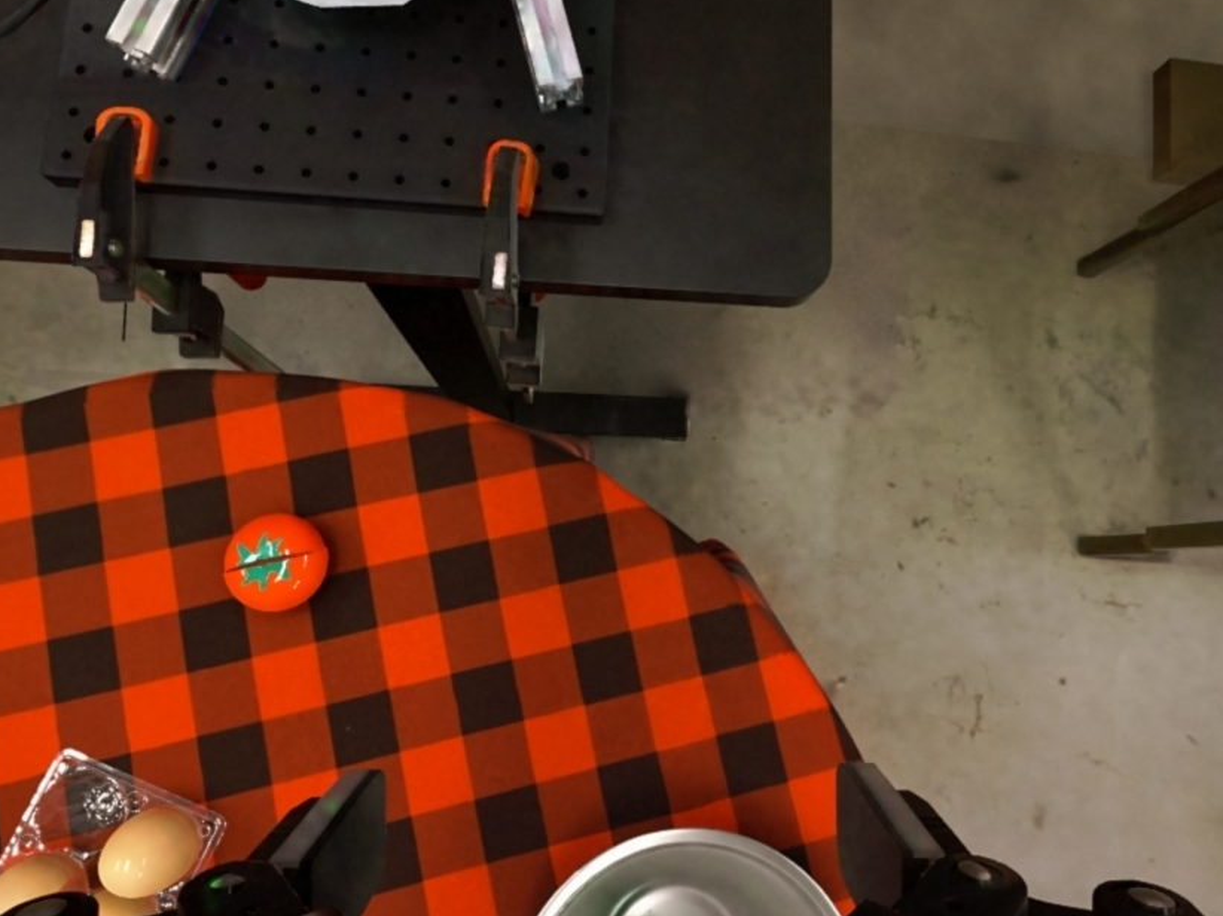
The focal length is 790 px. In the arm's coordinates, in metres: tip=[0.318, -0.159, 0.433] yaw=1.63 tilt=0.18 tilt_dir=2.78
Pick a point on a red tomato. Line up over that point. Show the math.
Red tomato: pixel (262, 536)
Spot straight below the gripper: (582, 647)
Gap right in the picture: about -0.193 m
Gap up in the picture: about 0.069 m
Picture right, in the arm's axes = (cos(yaw), sin(yaw)) = (cos(1.63), sin(1.63)) = (-0.059, 0.998)
Picture up, in the arm's axes = (-sin(yaw), cos(yaw)) = (-0.998, -0.059)
Move = gap right * picture right + gap up * picture up = -0.193 * (-0.059, 0.998) + 0.069 * (-0.998, -0.059) = (-0.057, -0.197) m
New position = tip + move = (0.318, -0.159) + (-0.057, -0.197) = (0.261, -0.356) m
Length of the move = sqrt((-0.057)^2 + (-0.197)^2) = 0.205 m
Lined up before the move (within 0.02 m)? 0.205 >= 0.02, so no
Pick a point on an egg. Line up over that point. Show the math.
Egg: pixel (131, 864)
Spot straight below the gripper: (582, 647)
Gap right in the picture: about -0.241 m
Gap up in the picture: about -0.108 m
Picture right, in the arm's axes = (cos(yaw), sin(yaw)) = (cos(1.63), sin(1.63)) = (-0.059, 0.998)
Picture up, in the arm's axes = (-sin(yaw), cos(yaw)) = (-0.998, -0.059)
Move = gap right * picture right + gap up * picture up = -0.241 * (-0.059, 0.998) + (-0.108) * (-0.998, -0.059) = (0.122, -0.234) m
New position = tip + move = (0.318, -0.159) + (0.122, -0.234) = (0.440, -0.393) m
Length of the move = sqrt(0.122^2 + (-0.234)^2) = 0.264 m
Lined up before the move (within 0.02 m)? 0.264 >= 0.02, so no
